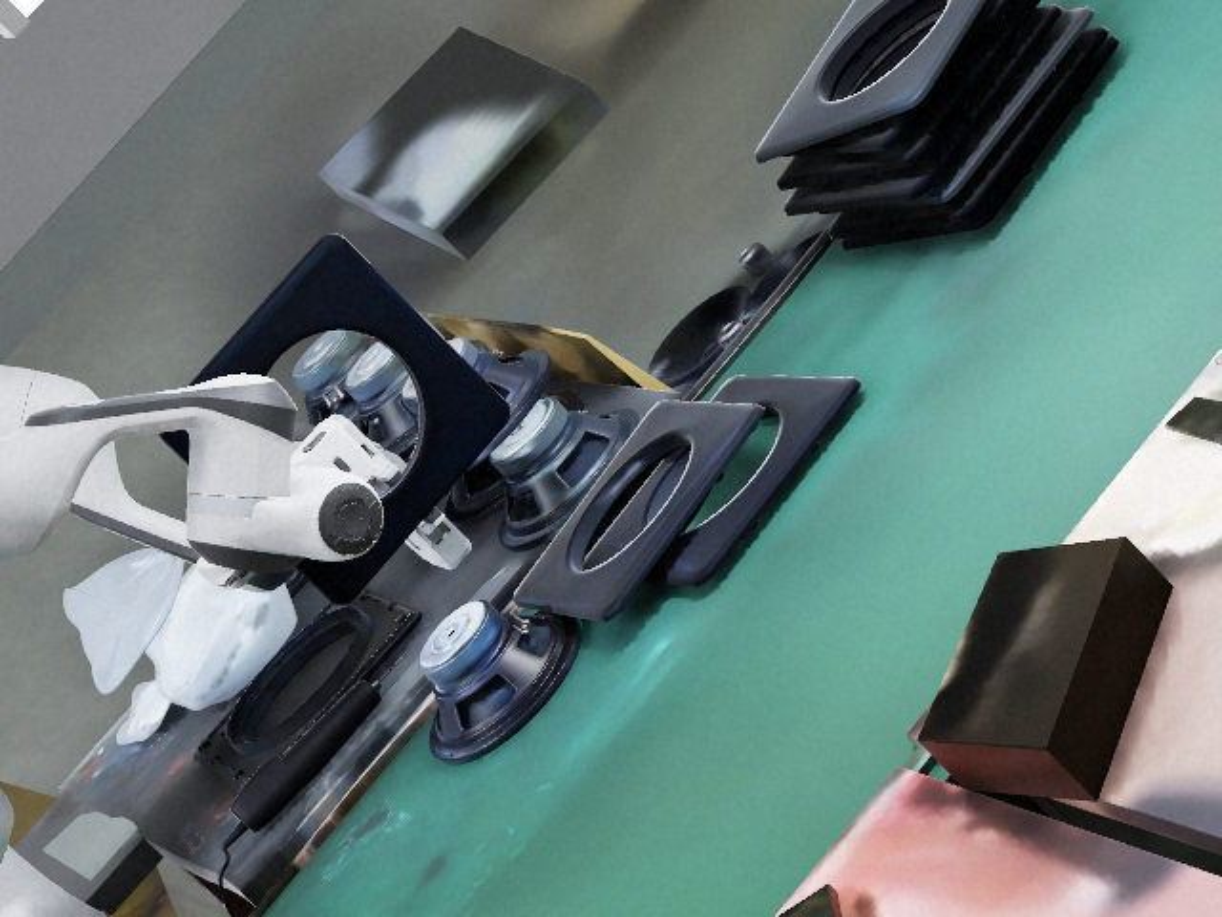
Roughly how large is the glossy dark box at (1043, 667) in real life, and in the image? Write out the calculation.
Real size ≈ 22.8 cm
Edge pixels: (999, 792), (1088, 541)
Size in pixels = sqrt((1088 - 999)^2 + (792 - 541)^2) = 266 px
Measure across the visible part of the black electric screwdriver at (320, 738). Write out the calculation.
Real size ≈ 25.7 cm
Edge pixels: (238, 821), (406, 653)
Size in pixels = sqrt((406 - 238)^2 + (821 - 653)^2) = 238 px
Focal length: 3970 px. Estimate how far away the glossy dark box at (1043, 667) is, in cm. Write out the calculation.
Distance from the camera = focal length * real size / size in pixels = 3970 * 22.8 / 266 = 340.3 cm
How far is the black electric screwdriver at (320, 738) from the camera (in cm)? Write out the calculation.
Distance from the camera = focal length * real size / size in pixels = 3970 * 25.7 / 238 = 428.7 cm
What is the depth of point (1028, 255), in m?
3.991
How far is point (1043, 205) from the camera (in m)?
4.050
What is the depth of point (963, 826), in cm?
325.6
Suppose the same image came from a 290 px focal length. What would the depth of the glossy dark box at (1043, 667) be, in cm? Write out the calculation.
Distance from the camera = focal length * real size / size in pixels = 290 * 22.8 / 266 = 24.9 cm
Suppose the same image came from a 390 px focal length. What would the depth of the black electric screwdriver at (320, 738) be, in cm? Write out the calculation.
Distance from the camera = focal length * real size / size in pixels = 390 * 25.7 / 238 = 42.1 cm
